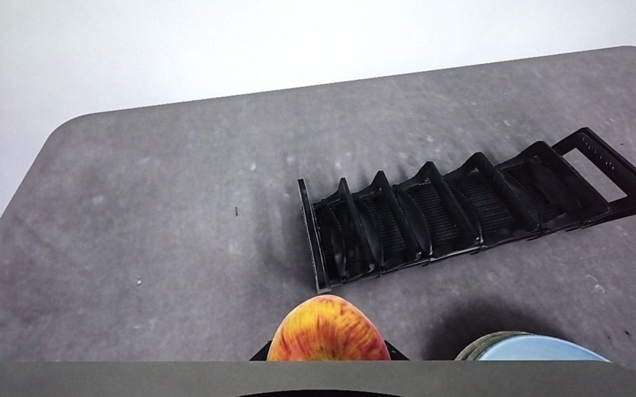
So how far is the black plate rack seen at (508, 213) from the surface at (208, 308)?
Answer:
415 millimeters
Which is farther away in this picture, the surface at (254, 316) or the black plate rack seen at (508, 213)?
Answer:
the black plate rack seen at (508, 213)
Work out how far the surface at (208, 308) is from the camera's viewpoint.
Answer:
234 millimeters
